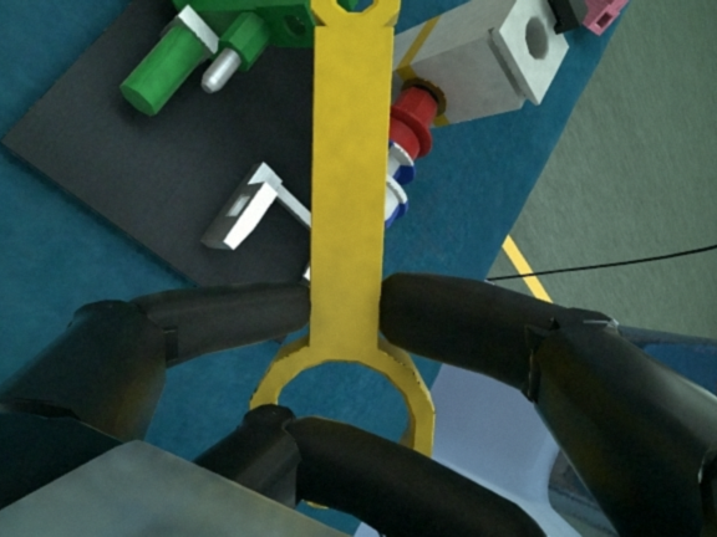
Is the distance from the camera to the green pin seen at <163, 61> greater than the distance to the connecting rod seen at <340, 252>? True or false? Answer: true
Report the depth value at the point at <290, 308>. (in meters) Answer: Roughly 0.103m.
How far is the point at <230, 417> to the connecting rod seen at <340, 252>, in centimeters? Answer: Best guess: 18.9cm.
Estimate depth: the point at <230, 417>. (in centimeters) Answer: About 26.1cm.
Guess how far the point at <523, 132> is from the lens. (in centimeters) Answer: Approximately 42.0cm.
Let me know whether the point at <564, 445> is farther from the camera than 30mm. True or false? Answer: true
